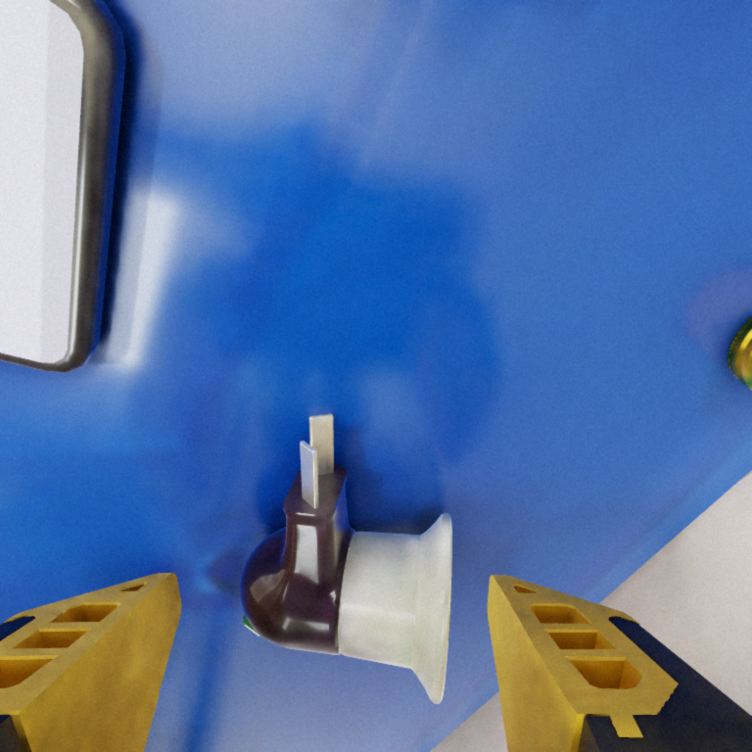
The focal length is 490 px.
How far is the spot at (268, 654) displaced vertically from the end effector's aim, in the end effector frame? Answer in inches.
2.6 inches down
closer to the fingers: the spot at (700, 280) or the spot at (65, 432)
the spot at (65, 432)
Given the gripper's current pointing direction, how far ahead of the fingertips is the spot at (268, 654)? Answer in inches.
approx. 1.6 inches
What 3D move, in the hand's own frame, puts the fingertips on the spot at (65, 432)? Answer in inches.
2.7 inches left, then 1.9 inches up, then 0.2 inches forward
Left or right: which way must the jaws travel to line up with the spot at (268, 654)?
left
